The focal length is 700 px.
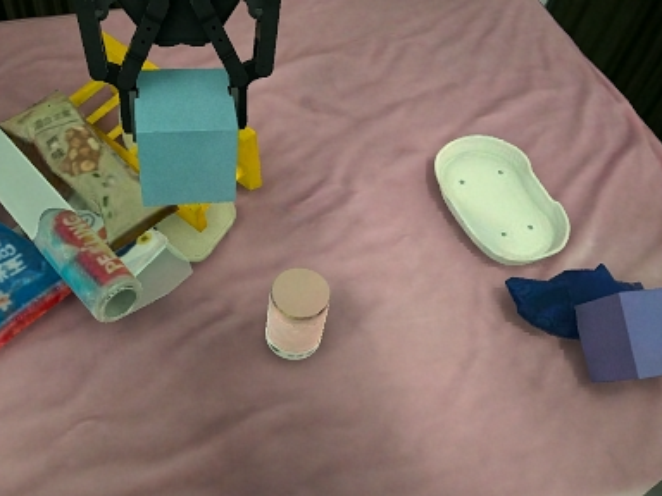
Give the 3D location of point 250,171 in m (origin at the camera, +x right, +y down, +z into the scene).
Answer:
(-0.080, -0.077, 0.698)

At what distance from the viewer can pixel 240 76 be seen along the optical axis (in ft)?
1.602

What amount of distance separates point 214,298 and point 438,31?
1.637 ft

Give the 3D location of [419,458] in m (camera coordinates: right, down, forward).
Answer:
(0.073, 0.174, 0.585)

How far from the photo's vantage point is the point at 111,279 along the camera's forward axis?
1.870ft

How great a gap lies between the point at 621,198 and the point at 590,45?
2.345 ft

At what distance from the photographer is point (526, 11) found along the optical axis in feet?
3.210

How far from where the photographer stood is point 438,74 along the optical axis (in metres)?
0.877

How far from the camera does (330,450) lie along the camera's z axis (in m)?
0.579

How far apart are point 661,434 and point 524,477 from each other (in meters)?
0.135

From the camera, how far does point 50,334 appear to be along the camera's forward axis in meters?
0.606

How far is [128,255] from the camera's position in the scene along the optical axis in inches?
25.52

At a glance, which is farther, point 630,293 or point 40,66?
point 40,66

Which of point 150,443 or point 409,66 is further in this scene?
point 409,66

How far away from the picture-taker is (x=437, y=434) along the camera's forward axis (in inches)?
23.60

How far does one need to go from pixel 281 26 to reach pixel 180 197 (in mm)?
461

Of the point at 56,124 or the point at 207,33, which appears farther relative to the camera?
the point at 56,124
